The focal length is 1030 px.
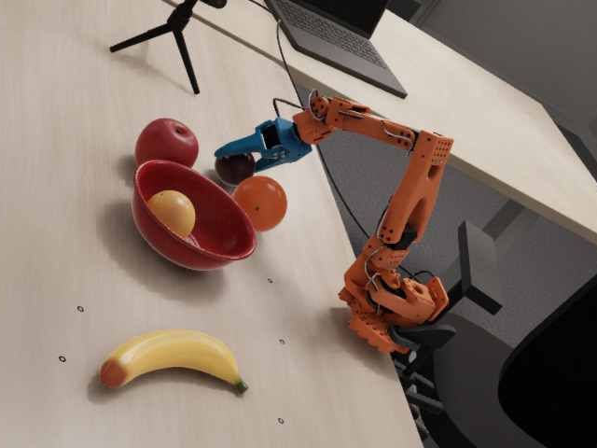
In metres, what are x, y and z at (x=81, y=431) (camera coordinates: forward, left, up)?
(0.888, 0.186, -0.178)

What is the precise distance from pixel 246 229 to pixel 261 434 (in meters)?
0.285

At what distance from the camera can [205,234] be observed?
4.100ft

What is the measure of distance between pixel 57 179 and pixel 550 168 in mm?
1632

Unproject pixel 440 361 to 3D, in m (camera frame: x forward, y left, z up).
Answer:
(1.991, -0.275, -0.266)

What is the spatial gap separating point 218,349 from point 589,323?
31.85 inches

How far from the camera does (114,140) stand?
4.291 ft

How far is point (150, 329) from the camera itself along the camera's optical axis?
1056mm

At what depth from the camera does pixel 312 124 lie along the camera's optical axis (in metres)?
1.331

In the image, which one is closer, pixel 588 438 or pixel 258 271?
pixel 258 271

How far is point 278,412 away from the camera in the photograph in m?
1.080

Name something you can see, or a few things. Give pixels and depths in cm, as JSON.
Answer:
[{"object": "yellow banana", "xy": [136, 359], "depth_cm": 95.3}, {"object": "red bowl", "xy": [221, 247], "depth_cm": 123.6}]

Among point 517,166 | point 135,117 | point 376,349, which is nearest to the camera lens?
point 376,349

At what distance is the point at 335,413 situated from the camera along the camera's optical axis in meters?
1.143

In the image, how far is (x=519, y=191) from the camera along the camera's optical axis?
7.299 feet

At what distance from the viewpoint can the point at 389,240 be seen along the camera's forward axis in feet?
4.082

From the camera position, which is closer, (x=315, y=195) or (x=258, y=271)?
(x=258, y=271)

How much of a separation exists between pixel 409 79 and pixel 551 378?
887 mm
